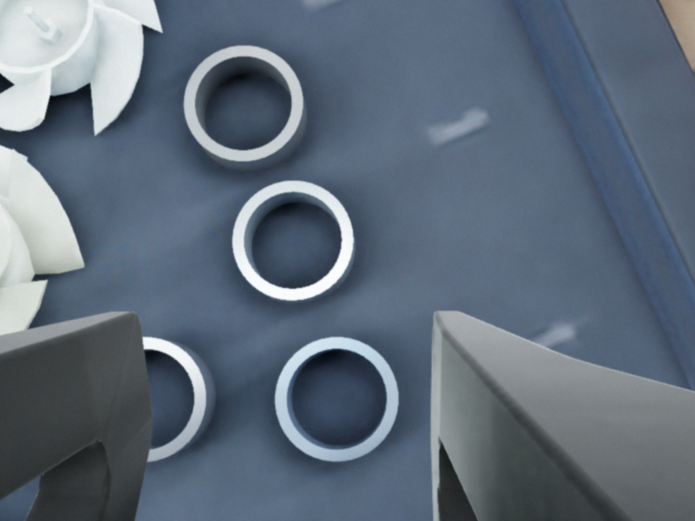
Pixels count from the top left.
the spot at pixel x=541, y=175 camera depth (centimetres) = 20
distance from camera to the silver ring near x=206, y=77 (centimetres) = 19
Distance (the spot at pixel x=489, y=321, the silver ring near x=206, y=77) (centimetres) = 8
depth to the spot at pixel x=489, y=321 (centimetres) = 19
lens-to-spot at pixel x=176, y=355 distance (centimetres) = 18
camera-to-spot at pixel x=437, y=10 distance (centimetres) = 20
camera-to-spot at pixel x=90, y=82 distance (centimetres) = 20
